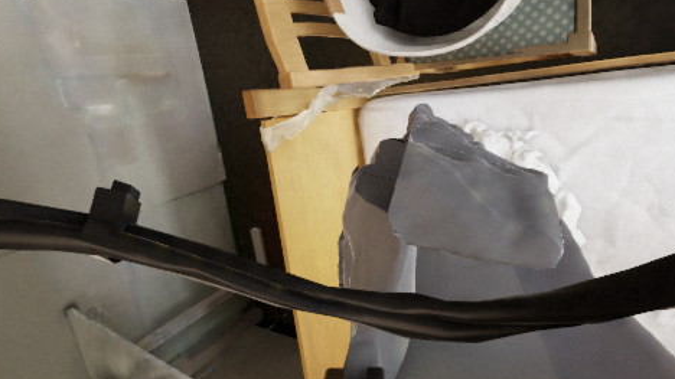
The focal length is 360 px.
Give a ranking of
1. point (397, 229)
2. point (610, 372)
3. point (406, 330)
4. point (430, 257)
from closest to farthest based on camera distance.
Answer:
1. point (406, 330)
2. point (397, 229)
3. point (610, 372)
4. point (430, 257)

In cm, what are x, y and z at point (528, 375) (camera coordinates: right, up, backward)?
(9.6, -9.3, -18.0)

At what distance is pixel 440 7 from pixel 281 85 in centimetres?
33.9

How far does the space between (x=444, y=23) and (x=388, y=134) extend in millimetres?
417

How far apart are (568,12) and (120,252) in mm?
958

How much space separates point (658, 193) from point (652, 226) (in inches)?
2.96

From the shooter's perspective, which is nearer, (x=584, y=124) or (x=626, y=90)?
(x=626, y=90)

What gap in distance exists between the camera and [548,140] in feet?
2.651

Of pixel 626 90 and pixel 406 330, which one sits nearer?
pixel 406 330

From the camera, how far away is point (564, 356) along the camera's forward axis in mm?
192

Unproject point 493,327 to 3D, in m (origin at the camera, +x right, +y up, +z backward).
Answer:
(0.029, -0.026, -0.067)

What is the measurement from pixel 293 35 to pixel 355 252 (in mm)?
630

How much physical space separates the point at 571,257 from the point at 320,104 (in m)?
0.763

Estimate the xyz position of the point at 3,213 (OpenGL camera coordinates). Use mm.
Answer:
(-73, -5, -86)

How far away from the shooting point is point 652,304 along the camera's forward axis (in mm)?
46

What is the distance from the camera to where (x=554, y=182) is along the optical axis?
796mm

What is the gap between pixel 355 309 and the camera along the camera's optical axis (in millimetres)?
82

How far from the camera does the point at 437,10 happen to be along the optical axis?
665mm

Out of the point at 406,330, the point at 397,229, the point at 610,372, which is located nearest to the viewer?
the point at 406,330

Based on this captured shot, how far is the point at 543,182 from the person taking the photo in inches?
7.62

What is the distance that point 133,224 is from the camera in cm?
9.2

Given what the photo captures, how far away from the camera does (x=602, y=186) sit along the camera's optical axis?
0.774 metres
